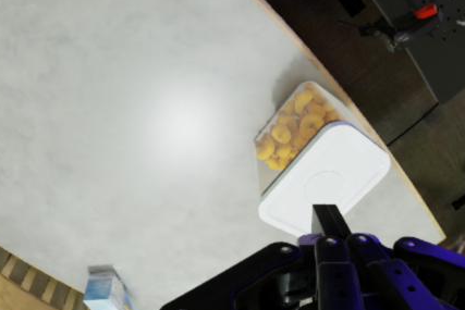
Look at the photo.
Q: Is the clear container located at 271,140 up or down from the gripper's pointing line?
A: down
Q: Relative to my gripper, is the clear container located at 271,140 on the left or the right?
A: left
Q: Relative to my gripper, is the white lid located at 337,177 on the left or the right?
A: right
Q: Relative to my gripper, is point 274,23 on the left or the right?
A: left
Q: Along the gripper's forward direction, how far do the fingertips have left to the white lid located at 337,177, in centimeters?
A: 21.2 cm
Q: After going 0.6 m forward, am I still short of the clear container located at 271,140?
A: no
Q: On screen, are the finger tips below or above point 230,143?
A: below
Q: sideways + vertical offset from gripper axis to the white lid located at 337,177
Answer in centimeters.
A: 5.6 cm right; 4.6 cm down
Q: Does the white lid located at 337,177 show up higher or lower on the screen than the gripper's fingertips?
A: higher
